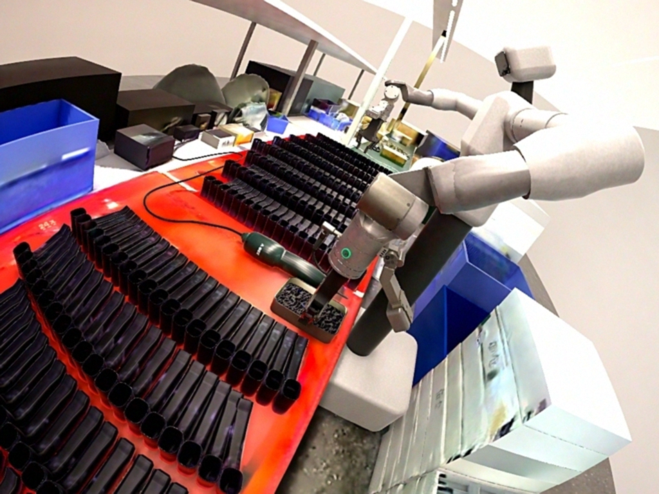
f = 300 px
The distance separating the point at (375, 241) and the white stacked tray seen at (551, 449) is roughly 804 mm.
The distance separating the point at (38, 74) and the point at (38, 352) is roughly 730 mm.
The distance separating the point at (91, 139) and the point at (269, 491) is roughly 714 mm.
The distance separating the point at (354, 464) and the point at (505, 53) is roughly 1504 mm.
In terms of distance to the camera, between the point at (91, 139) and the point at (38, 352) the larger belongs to the point at (91, 139).
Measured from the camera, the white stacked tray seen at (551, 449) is 538 mm away.
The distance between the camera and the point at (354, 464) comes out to 1016 mm.
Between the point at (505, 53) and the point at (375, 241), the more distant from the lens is the point at (505, 53).
